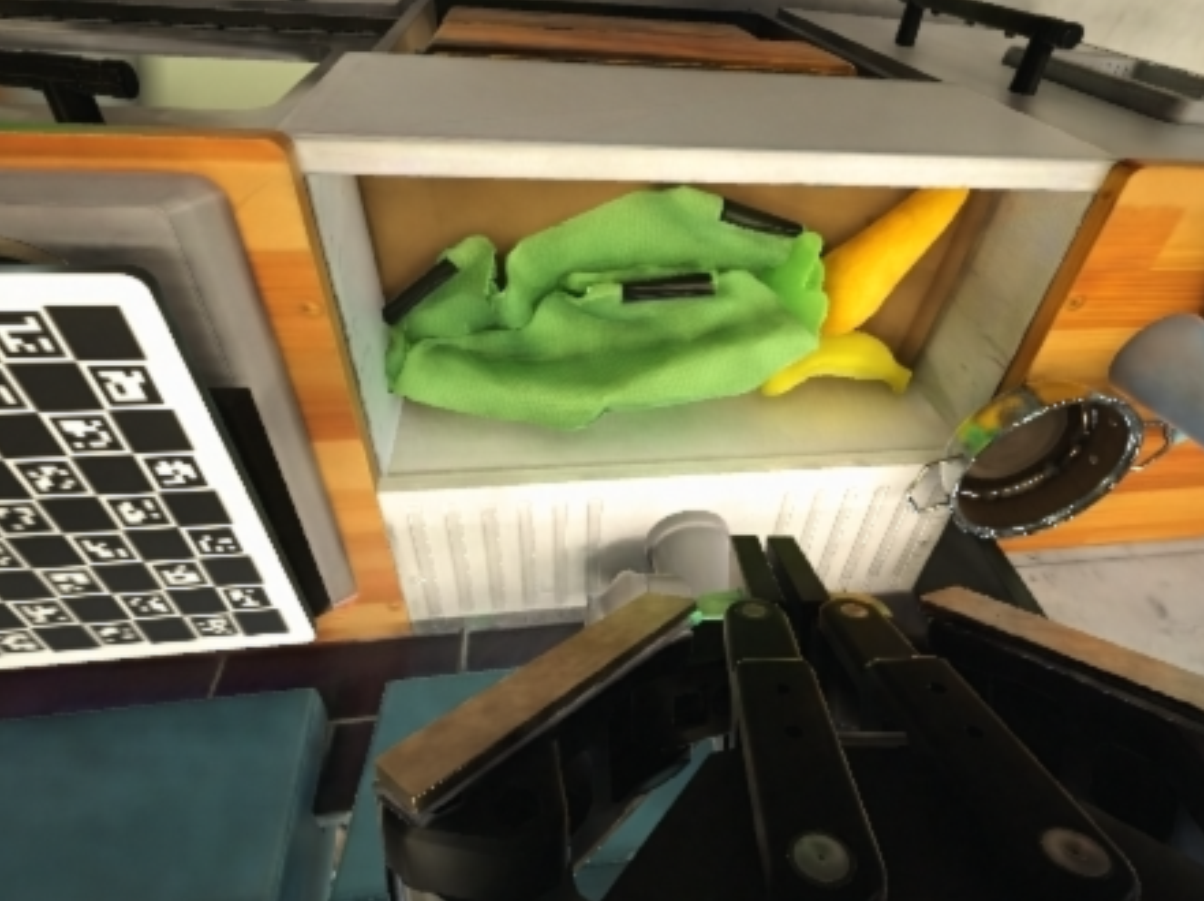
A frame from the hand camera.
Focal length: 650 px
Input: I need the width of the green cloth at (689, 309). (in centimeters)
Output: 10.0 cm or so.
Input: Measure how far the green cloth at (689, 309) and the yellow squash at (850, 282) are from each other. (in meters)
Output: Just about 0.085 m.
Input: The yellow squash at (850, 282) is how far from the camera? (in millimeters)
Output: 338 mm, roughly.
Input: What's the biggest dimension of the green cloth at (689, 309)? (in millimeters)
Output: About 204 mm, I think.
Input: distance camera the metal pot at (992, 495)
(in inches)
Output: I'd say 15.1 in.
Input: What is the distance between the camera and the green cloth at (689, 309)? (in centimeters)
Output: I'd say 35.1 cm.
